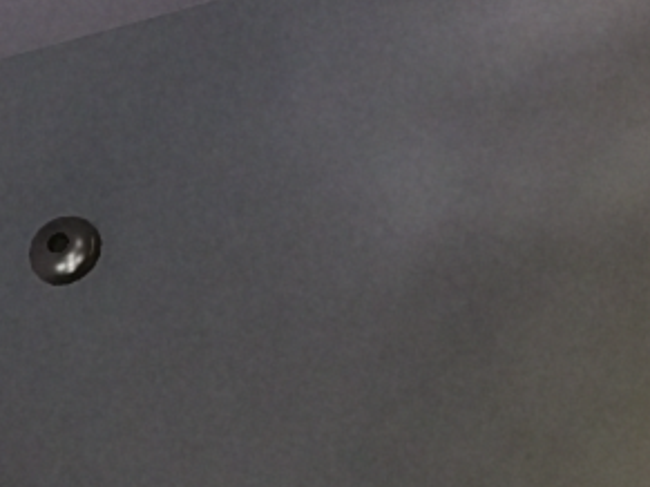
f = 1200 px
> Work out how far the surface at (534, 258) is from the camera's viewpoint. (Unit: inches) A rough figure will do. Just the number.
6
> Camera-to-surface at (610, 354) range (inches)? A rough figure will do. Just the number.
6
> Camera-to-surface at (307, 300) range (inches)? A rough figure will do. Just the number.
7
> How far is the surface at (112, 461) from me, looking through this camera (inches)? A rough figure will do. Just the number.
6
> Compute the depth of the surface at (213, 215) in camera coordinates. (Unit: inches) A rough figure will do. Just the number.
7
> What's the camera depth reading for the surface at (278, 41) (inches)? A rough figure will do. Just the number.
7
